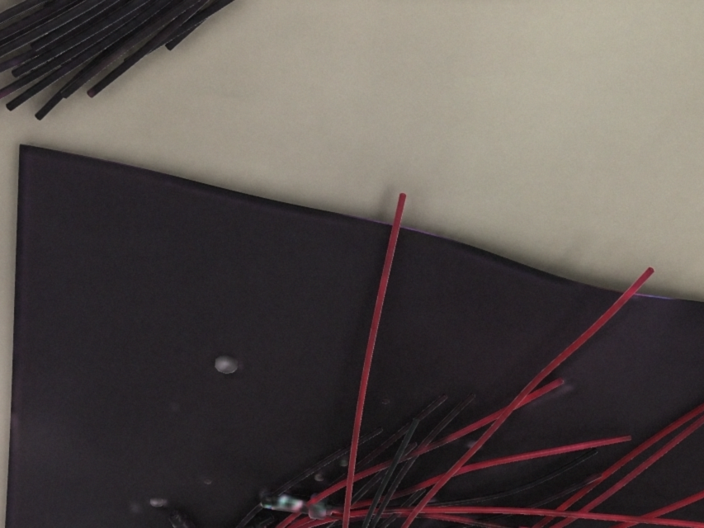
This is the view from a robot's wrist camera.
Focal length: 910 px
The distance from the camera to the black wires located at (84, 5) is 131 mm.
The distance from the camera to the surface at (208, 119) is 148 mm.
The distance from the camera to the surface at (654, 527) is 214 mm.
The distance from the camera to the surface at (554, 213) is 160 mm.
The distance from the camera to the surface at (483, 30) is 139 mm.
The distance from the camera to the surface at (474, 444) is 195 mm.
